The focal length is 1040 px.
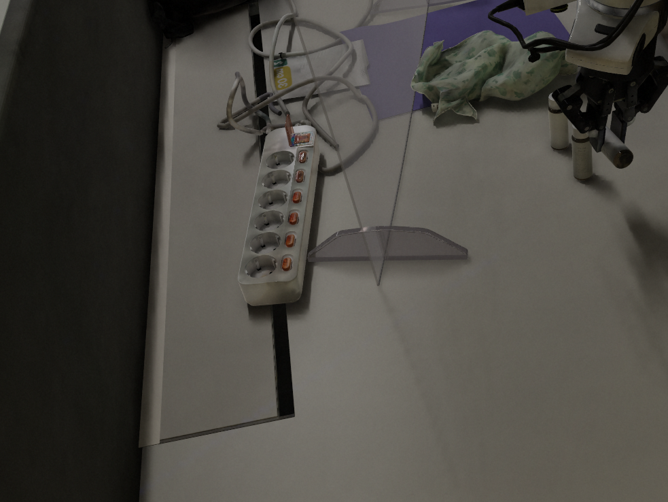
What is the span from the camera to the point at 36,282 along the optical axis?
0.90 m

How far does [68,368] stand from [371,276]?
1.378 feet

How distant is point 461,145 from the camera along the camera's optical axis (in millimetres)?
1404

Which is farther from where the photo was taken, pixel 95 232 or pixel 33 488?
pixel 95 232

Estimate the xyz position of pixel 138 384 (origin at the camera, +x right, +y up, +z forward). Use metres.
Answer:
(-0.223, -0.152, 1.191)

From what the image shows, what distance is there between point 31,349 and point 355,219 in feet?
1.84

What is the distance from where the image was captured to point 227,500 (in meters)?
1.04

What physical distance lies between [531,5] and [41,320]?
0.58 m

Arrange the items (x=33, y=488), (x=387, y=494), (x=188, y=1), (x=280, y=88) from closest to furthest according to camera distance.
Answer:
(x=33, y=488) < (x=387, y=494) < (x=280, y=88) < (x=188, y=1)

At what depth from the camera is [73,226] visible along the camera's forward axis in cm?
105.0

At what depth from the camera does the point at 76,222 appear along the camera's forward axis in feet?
3.48

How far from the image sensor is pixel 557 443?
3.334 feet

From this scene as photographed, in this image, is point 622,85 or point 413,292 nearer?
point 622,85

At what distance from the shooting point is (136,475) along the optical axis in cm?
111.0

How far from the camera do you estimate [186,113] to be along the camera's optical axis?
1594 millimetres

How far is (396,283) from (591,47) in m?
0.38

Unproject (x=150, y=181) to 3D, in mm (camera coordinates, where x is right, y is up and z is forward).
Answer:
(-261, 99, 1485)
